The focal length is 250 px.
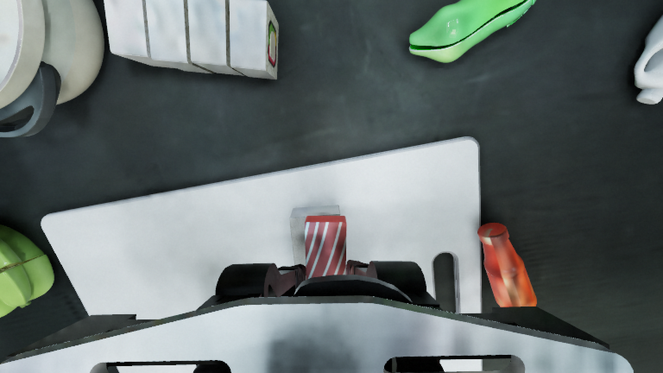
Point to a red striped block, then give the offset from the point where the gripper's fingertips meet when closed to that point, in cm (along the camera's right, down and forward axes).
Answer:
[328,235], offset (0.2, -3.0, -2.1)

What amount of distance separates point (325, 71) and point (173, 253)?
0.644 ft

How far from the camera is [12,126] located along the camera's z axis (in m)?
0.150

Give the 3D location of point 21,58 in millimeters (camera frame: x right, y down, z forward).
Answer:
(-153, -63, 121)

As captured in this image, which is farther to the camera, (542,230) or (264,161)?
(542,230)

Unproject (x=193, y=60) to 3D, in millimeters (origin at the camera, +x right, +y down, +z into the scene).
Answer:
(-81, -75, 145)

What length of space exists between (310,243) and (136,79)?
175 millimetres

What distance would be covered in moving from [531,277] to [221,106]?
1.039 ft

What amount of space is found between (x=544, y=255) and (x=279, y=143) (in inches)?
10.31

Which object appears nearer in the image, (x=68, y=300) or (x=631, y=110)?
(x=631, y=110)

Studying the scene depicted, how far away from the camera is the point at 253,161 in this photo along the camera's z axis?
0.200m

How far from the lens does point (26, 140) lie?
7.50 inches

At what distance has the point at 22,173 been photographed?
197mm

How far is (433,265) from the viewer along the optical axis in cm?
22.9

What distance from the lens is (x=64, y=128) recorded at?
0.620 ft

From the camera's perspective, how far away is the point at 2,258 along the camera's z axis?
0.603ft

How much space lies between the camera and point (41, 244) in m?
0.214

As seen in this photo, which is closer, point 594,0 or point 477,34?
point 477,34
